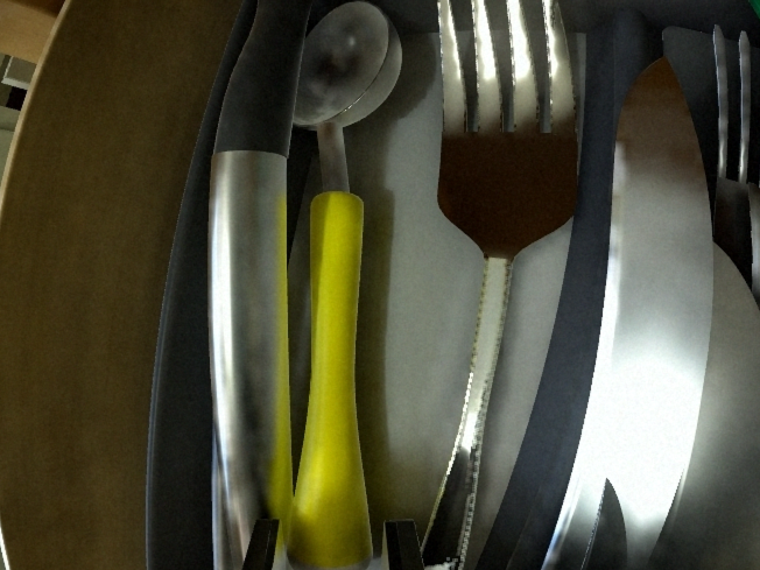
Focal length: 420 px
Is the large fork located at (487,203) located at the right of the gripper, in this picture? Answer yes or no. Yes
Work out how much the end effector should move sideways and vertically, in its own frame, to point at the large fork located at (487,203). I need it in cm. 4.1 centimetres right, 9.4 centimetres up
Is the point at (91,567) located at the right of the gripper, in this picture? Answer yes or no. No
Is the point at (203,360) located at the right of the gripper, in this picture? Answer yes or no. No
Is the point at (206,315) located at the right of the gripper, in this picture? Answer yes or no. No
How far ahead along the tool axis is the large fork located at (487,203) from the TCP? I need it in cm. Approximately 1.6 centimetres
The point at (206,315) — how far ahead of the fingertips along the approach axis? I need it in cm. Approximately 3.1 centimetres
